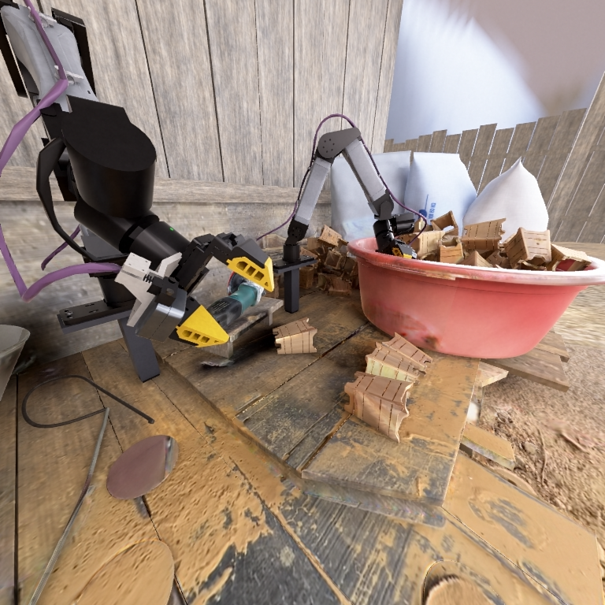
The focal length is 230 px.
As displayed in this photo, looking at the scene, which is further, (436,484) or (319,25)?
(319,25)

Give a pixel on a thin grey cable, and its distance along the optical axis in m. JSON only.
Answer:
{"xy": [35, 597], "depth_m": 0.246}

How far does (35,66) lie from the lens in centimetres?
24.8

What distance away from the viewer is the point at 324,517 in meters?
0.32

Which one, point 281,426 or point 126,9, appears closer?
point 281,426

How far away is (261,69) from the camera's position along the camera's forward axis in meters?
0.89

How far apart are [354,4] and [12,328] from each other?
6.136 feet

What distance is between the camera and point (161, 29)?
647mm

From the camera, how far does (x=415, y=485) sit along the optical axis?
1.111 ft

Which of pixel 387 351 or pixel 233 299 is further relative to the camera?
pixel 233 299

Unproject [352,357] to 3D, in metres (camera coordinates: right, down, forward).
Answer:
(0.142, 0.155, 0.649)

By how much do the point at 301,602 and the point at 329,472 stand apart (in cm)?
12.8

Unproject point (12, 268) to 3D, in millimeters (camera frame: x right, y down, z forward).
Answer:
(-246, -29, 195)

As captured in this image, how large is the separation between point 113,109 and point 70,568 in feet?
1.64

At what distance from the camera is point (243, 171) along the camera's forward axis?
94.2 cm

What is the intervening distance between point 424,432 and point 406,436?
0.04 metres

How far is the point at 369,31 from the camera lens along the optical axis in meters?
1.28

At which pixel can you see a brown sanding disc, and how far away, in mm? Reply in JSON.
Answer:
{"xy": [143, 458], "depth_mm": 391}

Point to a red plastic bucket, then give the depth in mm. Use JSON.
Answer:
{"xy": [432, 301], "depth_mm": 606}

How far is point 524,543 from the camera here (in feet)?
0.99
